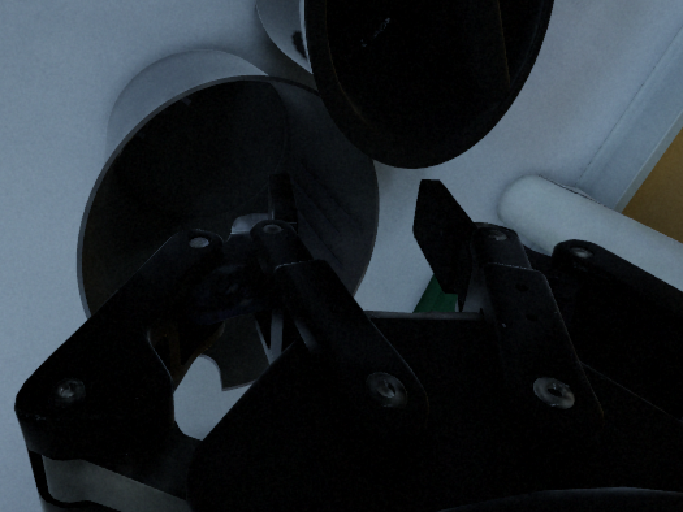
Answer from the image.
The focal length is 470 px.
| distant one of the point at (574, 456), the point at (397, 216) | The point at (397, 216) |
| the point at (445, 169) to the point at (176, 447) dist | 0.446 m |
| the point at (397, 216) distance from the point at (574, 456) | 0.426 m |
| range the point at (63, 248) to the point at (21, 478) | 0.274 m |
